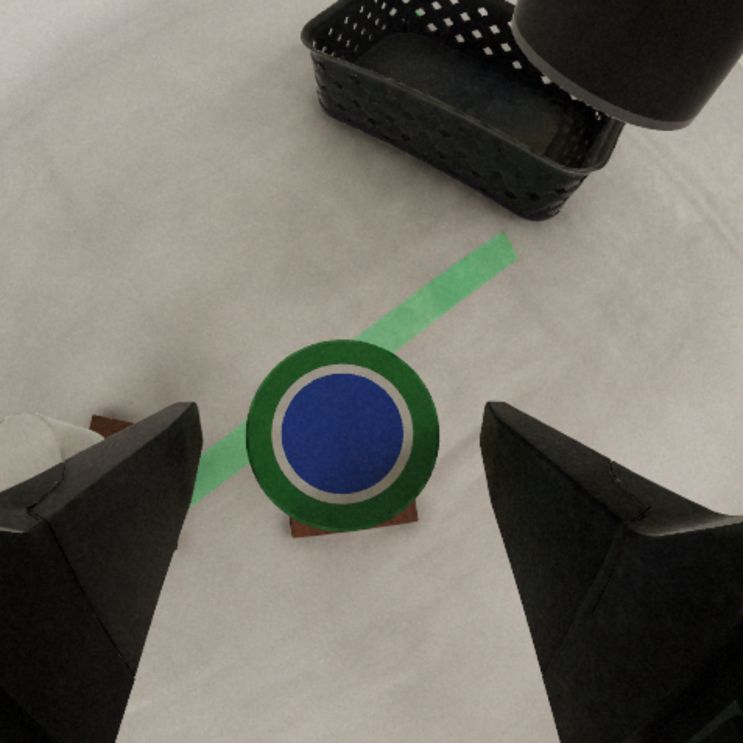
<question>In the wrist camera, up or down from the end effector centerline, how far is point (429, 620), in millimeters?</question>
<answer>down: 144 millimetres</answer>
<question>fingertips to point (21, 331) under 400 millimetres?</question>
<answer>yes</answer>
<question>How far does point (637, 338) sit to either side of the jaws, in millimeters?</question>
<answer>right: 174 millimetres</answer>
<question>Along the direction of approach, how far does point (637, 338) lie ahead of the tips, in millimeters?</question>
<answer>about 143 millimetres</answer>
<question>How far is point (429, 620) from where the picture was taken, in millimeters?</question>
<answer>about 207 millimetres</answer>
